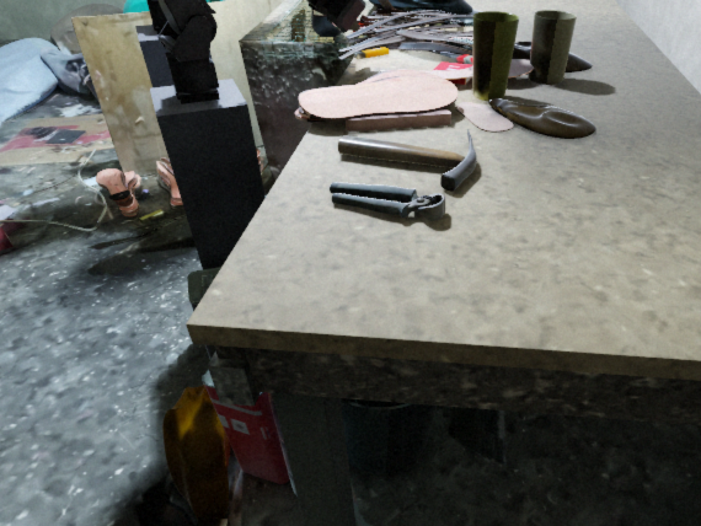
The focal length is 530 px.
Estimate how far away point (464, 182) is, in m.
0.687
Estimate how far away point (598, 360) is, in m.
0.460
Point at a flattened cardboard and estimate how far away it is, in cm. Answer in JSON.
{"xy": [97, 135], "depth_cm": 200.8}
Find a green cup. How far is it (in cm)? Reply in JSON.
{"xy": [492, 64], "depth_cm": 87.0}
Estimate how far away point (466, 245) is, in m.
0.576
